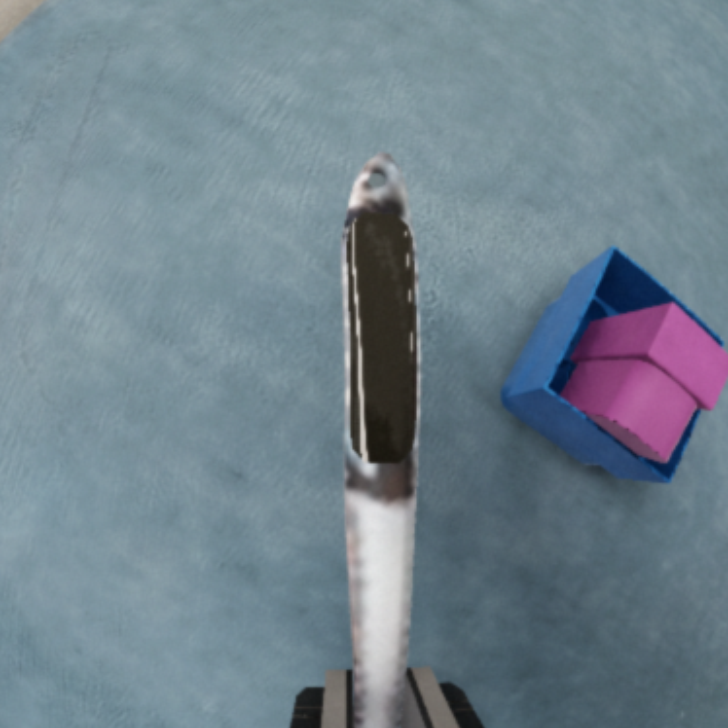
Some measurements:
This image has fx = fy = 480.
The forward distance from the fingertips along the gripper's axis to the pink block near (641, 363) is 0.9 centimeters.
In image space, the end effector points at the pink block near (641, 363) after moving up.
To grasp the pink block near (641, 363), the jaws have to slide right.
